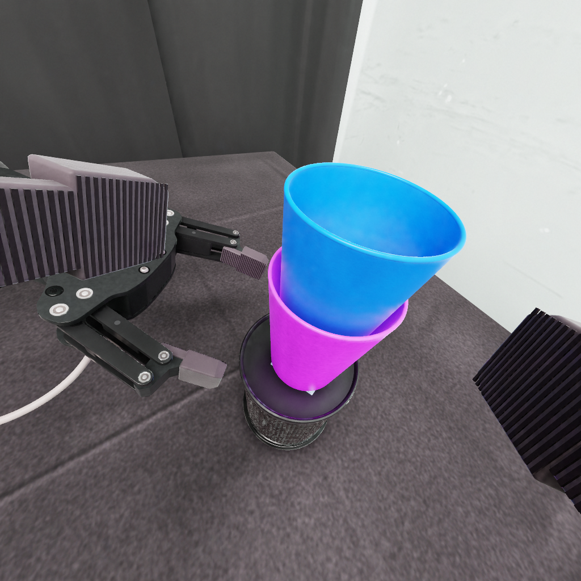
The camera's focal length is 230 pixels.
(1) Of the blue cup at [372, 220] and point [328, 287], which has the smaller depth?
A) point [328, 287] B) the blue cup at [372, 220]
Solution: A)
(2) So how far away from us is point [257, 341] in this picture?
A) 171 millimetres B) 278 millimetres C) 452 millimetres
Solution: A)
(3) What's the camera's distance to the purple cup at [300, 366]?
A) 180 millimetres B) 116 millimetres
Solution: B)
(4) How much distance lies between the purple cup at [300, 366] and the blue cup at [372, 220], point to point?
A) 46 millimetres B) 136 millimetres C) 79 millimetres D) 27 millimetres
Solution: C)
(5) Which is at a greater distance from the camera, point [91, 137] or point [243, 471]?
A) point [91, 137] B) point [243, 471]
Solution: A)
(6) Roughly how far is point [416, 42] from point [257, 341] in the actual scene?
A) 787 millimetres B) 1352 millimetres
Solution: A)
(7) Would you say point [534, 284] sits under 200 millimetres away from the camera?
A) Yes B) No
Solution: B)
